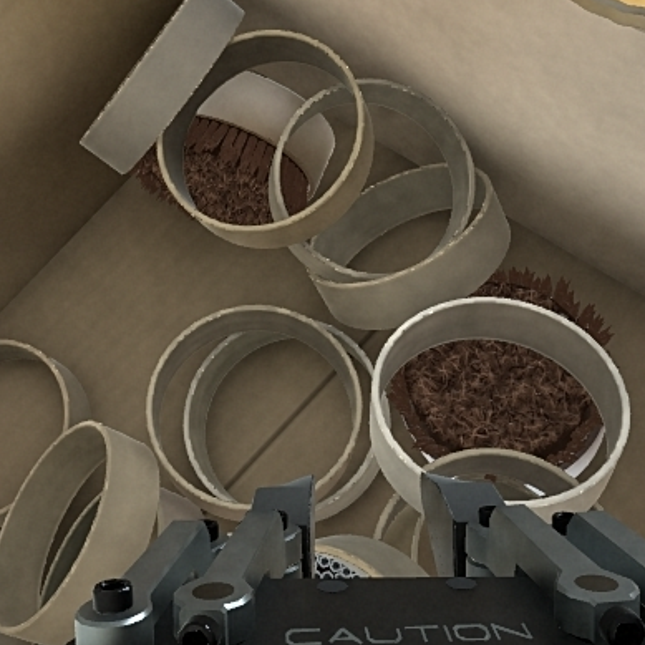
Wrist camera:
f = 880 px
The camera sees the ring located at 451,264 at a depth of 356 mm.
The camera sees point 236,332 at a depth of 408 mm.
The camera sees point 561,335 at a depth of 339 mm.
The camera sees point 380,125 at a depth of 443 mm.
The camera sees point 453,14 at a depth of 318 mm.
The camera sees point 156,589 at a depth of 124 mm.
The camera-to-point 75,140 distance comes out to 434 mm.
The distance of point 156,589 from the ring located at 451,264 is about 252 mm.
